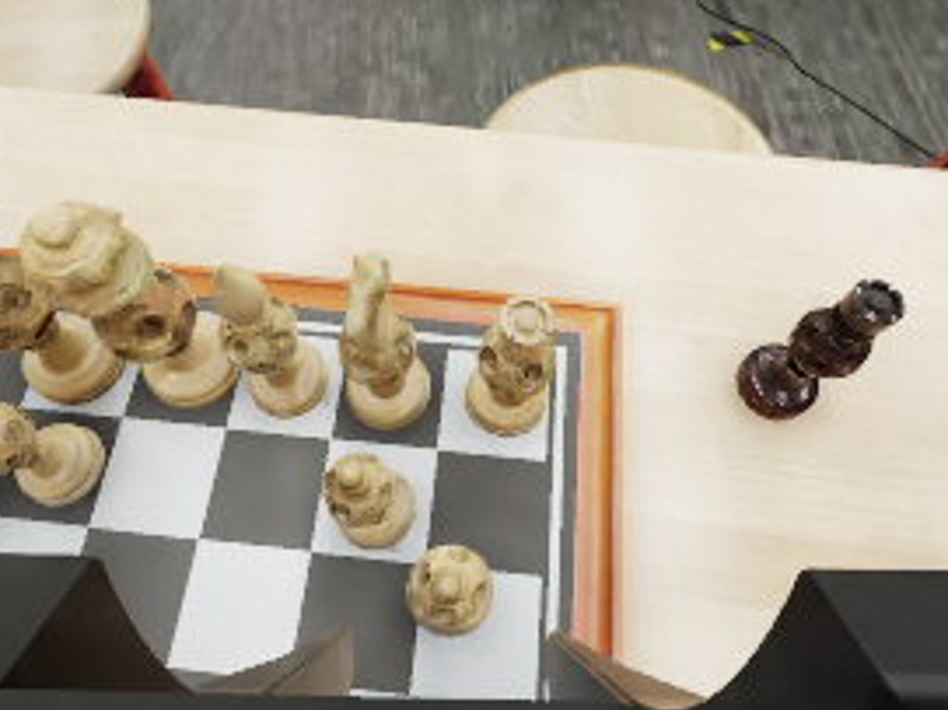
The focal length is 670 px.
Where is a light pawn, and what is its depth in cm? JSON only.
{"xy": [439, 592], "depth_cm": 16.1}
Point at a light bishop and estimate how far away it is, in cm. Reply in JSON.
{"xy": [274, 358], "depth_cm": 20.6}
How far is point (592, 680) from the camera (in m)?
0.105
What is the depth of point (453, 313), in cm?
26.8
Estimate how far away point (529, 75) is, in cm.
165.6
